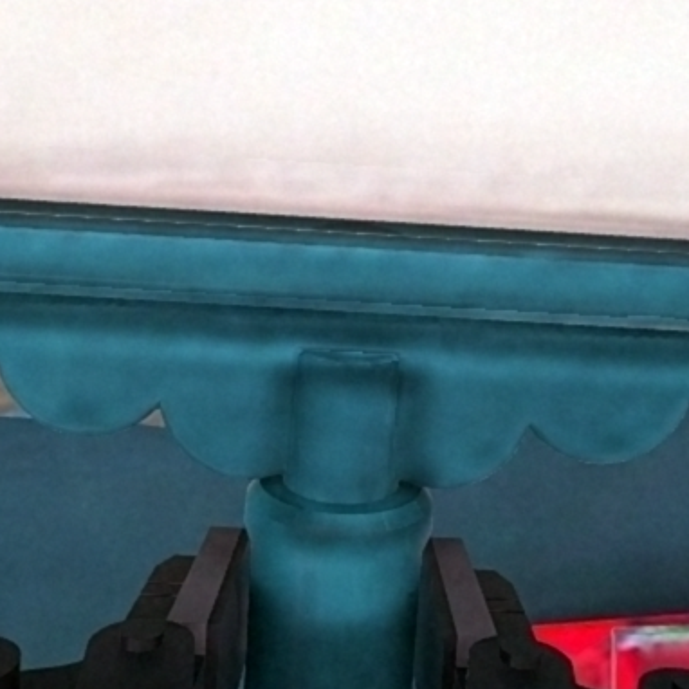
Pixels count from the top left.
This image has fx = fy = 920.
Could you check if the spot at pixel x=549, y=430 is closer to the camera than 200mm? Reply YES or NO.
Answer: YES
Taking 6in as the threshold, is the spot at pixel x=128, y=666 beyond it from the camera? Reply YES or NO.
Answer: NO
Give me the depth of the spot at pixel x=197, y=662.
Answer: 11.5cm
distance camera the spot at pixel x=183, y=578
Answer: 13.9cm
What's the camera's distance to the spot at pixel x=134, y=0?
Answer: 9.9cm
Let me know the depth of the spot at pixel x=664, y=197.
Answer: 11.0cm
